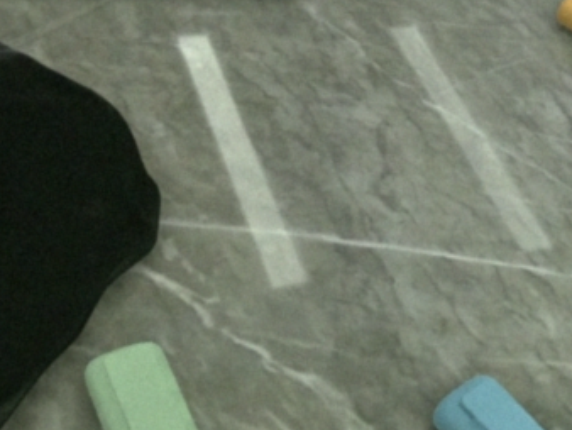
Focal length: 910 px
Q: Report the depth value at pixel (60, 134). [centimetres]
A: 30.0 cm
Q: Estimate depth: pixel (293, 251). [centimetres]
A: 31.8 cm
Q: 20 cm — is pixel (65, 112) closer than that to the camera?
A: no
